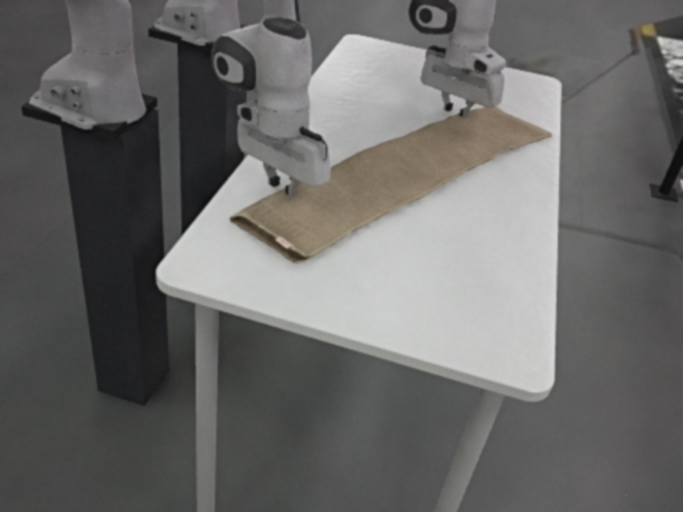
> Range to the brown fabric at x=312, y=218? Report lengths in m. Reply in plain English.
The distance from the camera to the brown fabric at x=312, y=218 is 1.18 meters.
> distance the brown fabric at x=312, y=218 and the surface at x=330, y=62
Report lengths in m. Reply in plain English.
The real-world distance between the brown fabric at x=312, y=218 and the surface at x=330, y=62 is approximately 0.72 meters.
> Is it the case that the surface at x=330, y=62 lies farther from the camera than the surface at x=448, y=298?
Yes
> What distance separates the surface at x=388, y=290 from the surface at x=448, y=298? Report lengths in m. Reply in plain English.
Going straight from the surface at x=388, y=290 to the surface at x=448, y=298 covers 0.10 meters.
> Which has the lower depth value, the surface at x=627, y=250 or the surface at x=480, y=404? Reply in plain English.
Between the surface at x=627, y=250 and the surface at x=480, y=404, the lens is nearest to the surface at x=480, y=404.
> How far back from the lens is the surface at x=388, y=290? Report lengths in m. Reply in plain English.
The camera sees the surface at x=388, y=290 at a depth of 1.07 meters.
